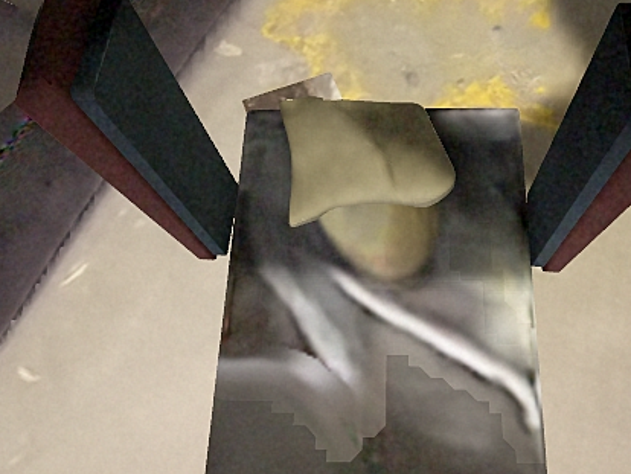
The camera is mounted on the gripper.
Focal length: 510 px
1. Between the beige putty blob at <326, 151> and pixel <387, 127>, what's the distance? Tell me briefly.
roughly 16 mm
2. Measure the straight-line distance from pixel <319, 130> to the dark rectangular panel at <409, 383>. Tell me briefly.
About 64 mm, straight-line.
3. What distance separates the beige putty blob at <326, 151> from the camera? Tell me briefly.
About 127 mm.
4. Find the depth of pixel <371, 211>. Tell me briefly.
Around 122 mm.
